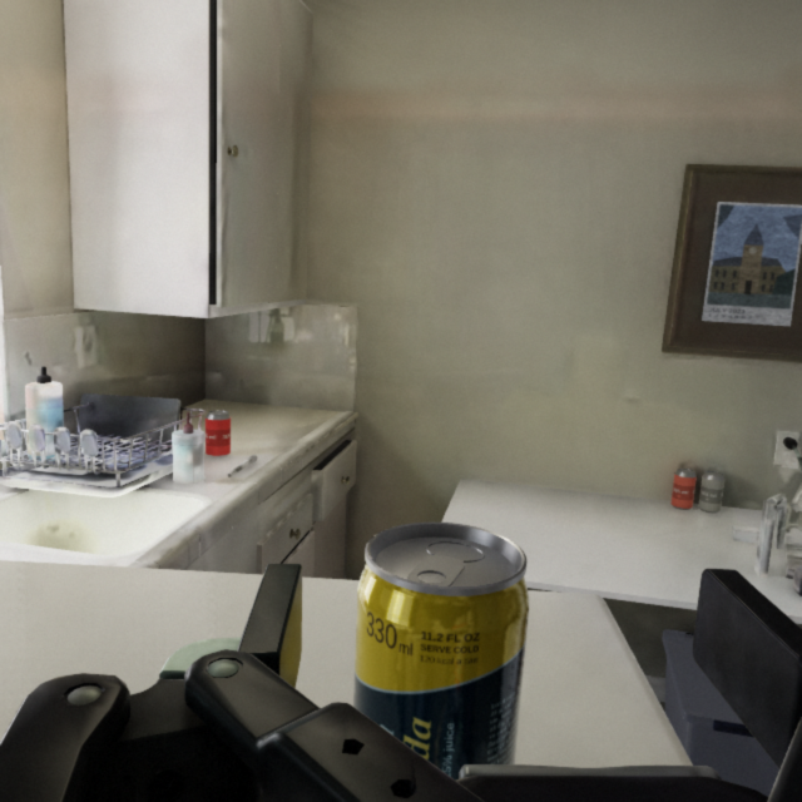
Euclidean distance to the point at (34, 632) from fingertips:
15.1 in
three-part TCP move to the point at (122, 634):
7.2 in left; 6.0 in down; 10.3 in forward
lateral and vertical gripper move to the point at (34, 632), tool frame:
9.3 in left; 5.9 in down
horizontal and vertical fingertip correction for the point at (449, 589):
0.2 in left; 0.8 in down
